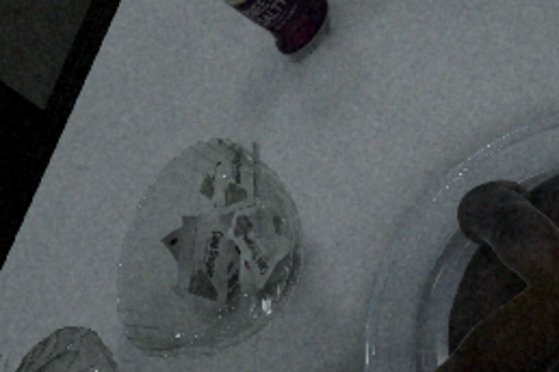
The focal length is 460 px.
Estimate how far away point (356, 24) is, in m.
0.301
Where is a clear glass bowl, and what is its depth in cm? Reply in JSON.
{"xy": [230, 174], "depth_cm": 28.5}
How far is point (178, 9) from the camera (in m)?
0.474
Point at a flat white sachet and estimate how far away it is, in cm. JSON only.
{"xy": [202, 284], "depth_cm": 29.1}
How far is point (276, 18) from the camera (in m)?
0.298
